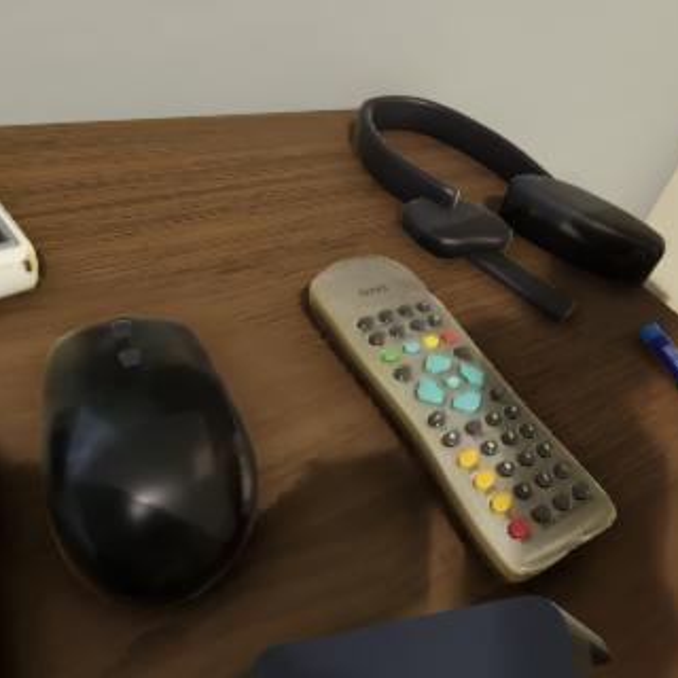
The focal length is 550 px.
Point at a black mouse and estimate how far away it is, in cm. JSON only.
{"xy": [123, 456], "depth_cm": 15.4}
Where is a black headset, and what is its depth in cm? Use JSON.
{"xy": [602, 229], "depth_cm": 31.9}
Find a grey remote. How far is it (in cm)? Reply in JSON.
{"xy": [407, 365], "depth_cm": 21.8}
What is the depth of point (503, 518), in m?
0.180
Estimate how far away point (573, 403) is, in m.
0.258
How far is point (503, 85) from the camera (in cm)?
53.2
